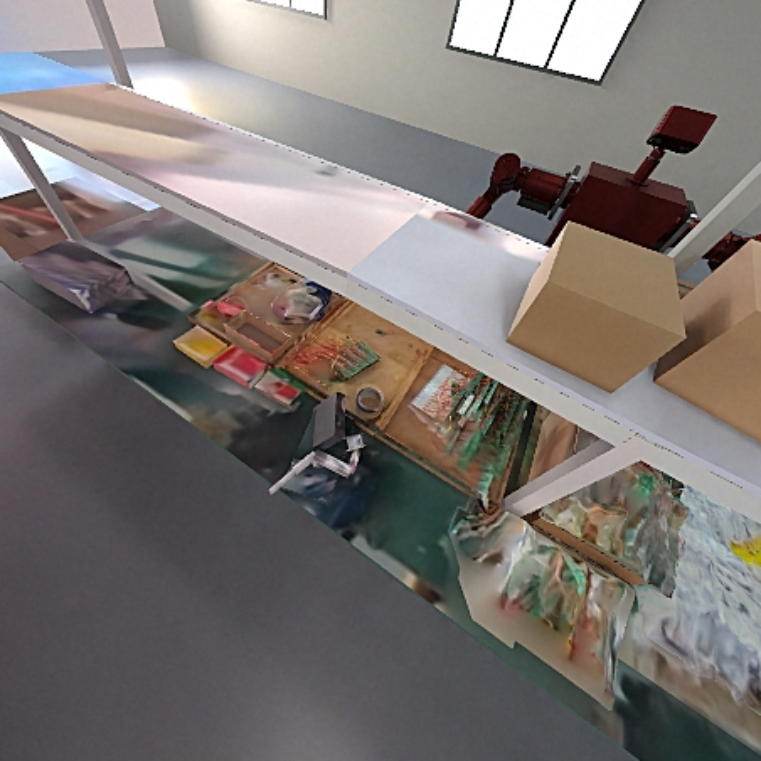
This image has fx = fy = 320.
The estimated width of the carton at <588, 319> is 10 inches.
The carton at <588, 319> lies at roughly 18 inches from the camera.
